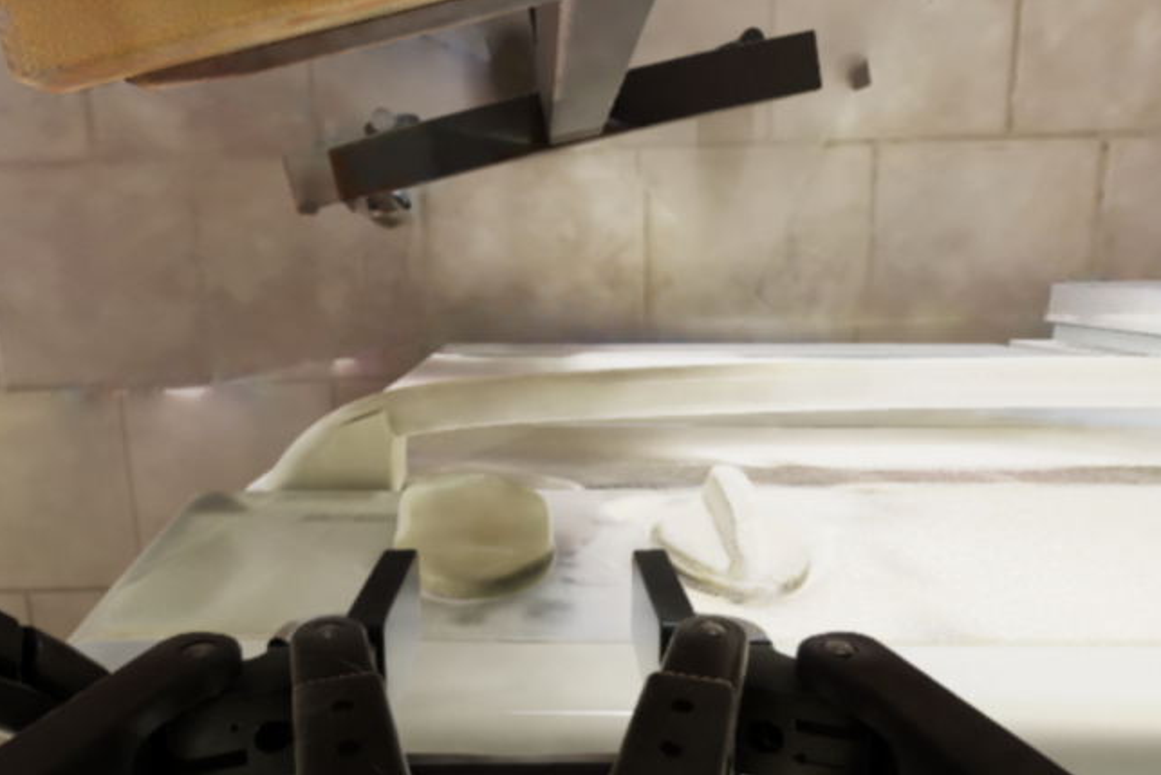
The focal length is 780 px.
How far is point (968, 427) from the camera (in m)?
0.477
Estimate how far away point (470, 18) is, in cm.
41.4
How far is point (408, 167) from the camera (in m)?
0.936
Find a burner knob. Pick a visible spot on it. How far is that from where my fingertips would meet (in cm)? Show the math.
Where the fingertips would meet: pixel (525, 591), depth ≈ 17.5 cm
Burner knob: pixel (502, 555), depth ≈ 25.9 cm
Forward = object depth - fingertip depth = 25.9 - 17.5 = 8.4 cm
Right of the fingertips ≈ -0.9 cm
Down from the fingertips ≈ 0.7 cm
Straight-line distance = √(forward² + right² + down²) = √(8.4² + (-0.9)² + 0.7²) = 8.5 cm
